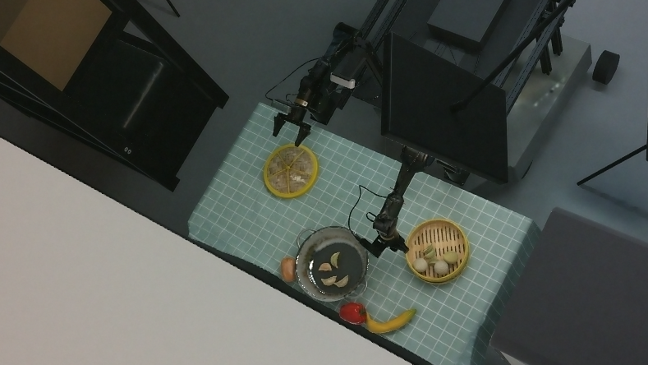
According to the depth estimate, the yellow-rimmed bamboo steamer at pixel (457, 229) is 3.0 metres from the camera.
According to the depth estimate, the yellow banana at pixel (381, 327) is 2.9 metres from the camera.
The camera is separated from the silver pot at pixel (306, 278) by 3.1 metres.
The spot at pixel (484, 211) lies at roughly 3.0 metres from the camera.
